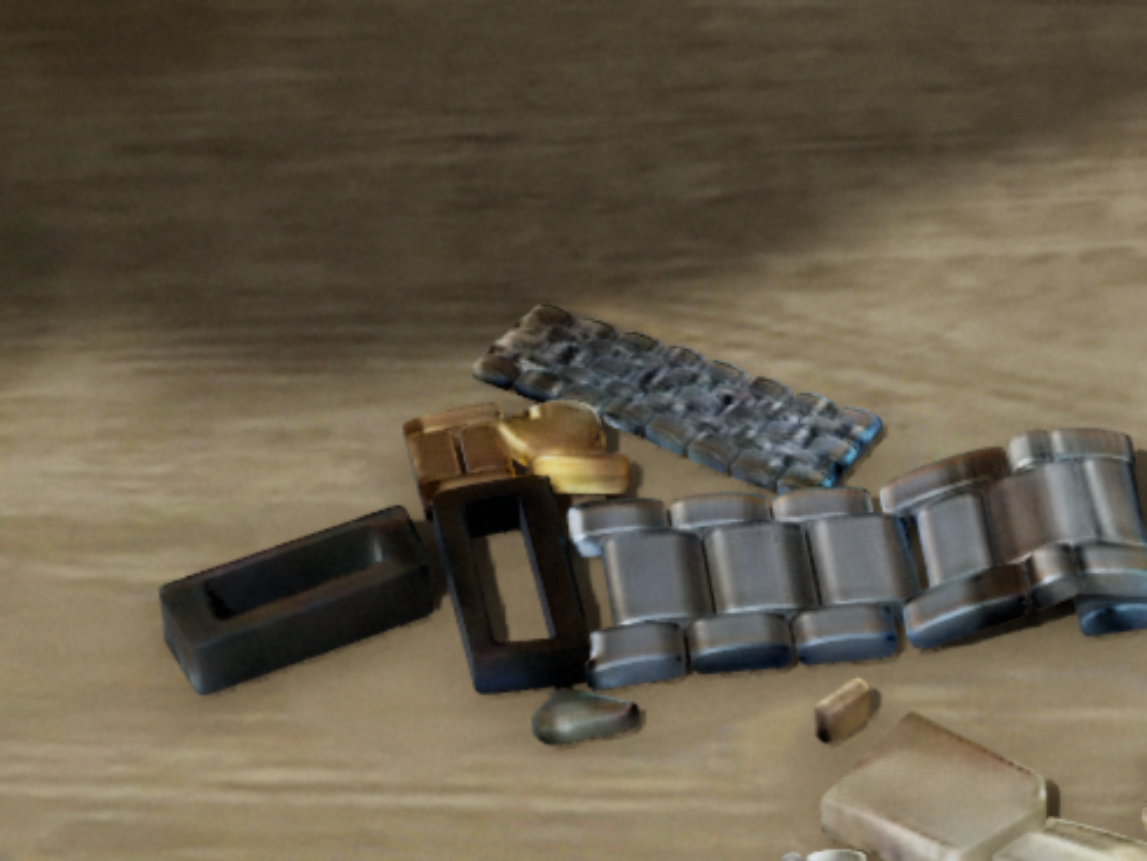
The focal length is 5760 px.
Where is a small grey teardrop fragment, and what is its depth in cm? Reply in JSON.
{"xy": [562, 721], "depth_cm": 53.6}
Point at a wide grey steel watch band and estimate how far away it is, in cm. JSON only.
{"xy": [1075, 543], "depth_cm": 54.2}
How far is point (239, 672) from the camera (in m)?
0.55
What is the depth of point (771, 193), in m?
0.60
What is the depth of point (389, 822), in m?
0.53
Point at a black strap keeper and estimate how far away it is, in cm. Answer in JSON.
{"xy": [239, 635], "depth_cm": 54.2}
